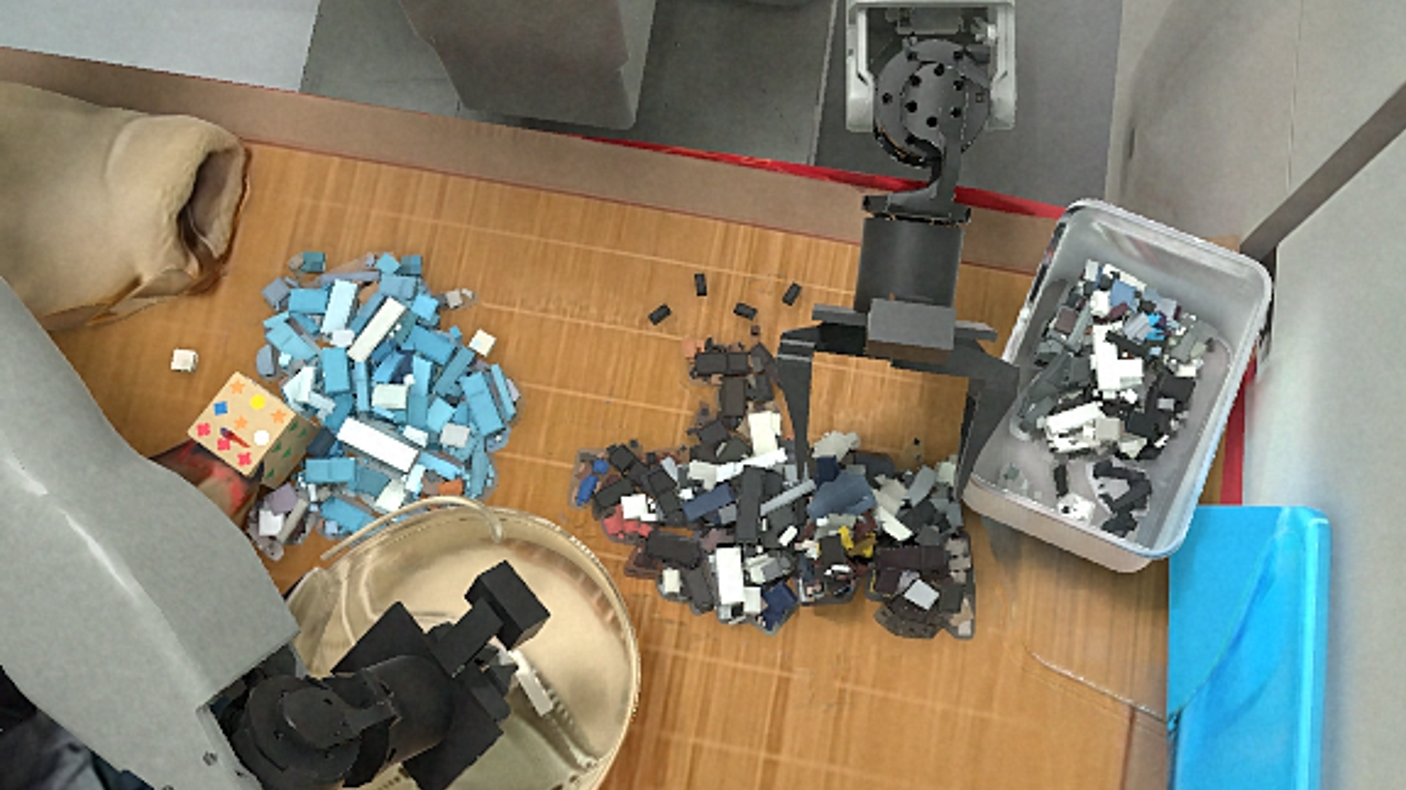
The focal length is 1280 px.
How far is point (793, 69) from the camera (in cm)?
124.6
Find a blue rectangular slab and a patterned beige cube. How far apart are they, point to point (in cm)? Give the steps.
Blue rectangular slab: pixel (1253, 681), depth ≈ 82.4 cm
Patterned beige cube: pixel (272, 419), depth ≈ 90.0 cm
Gap in the image plane ≈ 68.5 cm
Depth gap = 90.0 - 82.4 = 7.6 cm
Total distance = √(gap in the image plane² + depth gap²) = √(68.5² + 7.6²) = 68.9 cm
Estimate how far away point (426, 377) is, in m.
0.950
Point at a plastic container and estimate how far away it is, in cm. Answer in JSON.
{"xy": [1140, 248], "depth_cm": 88.5}
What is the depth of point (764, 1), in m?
1.255
